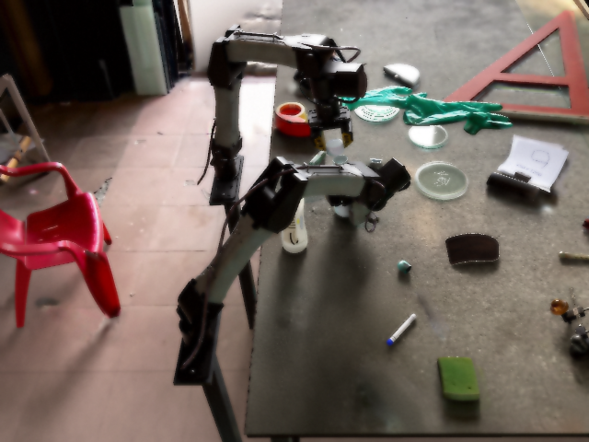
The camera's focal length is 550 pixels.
1. Where along the depth axis is the red plastic chair near 69,233, counting from the camera in feet?
approximately 7.0 ft
2. Where along the depth axis is the green rubber glove near 443,110, counting from the camera in feet?
approximately 5.8 ft
3. Where along the depth axis is the dark brown flat block near 462,244, counting from the camera in feet?
approximately 4.5 ft
4. Where along the depth axis is the white paper near 545,170, counting from the camera in feet?
approximately 5.1 ft
5. Where along the depth axis is the red triangle square near 575,75, counting from the camera in feet?
approximately 6.1 ft
6. Where along the depth axis is the clear glass disc near 426,133, counting from the camera in feet?
approximately 5.6 ft
